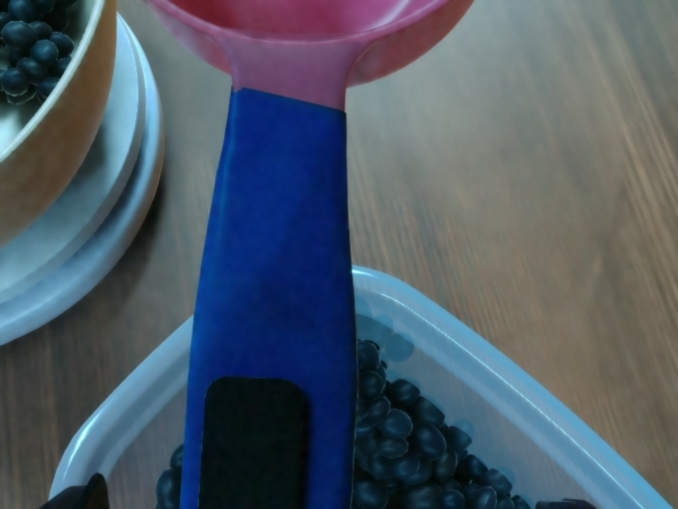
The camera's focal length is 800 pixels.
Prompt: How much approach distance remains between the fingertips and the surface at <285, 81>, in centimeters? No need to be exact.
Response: 5 cm

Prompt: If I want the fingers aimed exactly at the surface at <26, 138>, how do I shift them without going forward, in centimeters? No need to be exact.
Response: 7 cm to the left, 2 cm up

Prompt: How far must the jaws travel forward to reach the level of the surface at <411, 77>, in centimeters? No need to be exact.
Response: 23 cm

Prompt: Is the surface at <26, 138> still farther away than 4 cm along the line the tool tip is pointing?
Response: yes

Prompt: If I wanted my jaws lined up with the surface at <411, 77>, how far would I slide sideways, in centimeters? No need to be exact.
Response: 3 cm to the right

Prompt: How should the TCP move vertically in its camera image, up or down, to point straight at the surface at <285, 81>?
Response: up

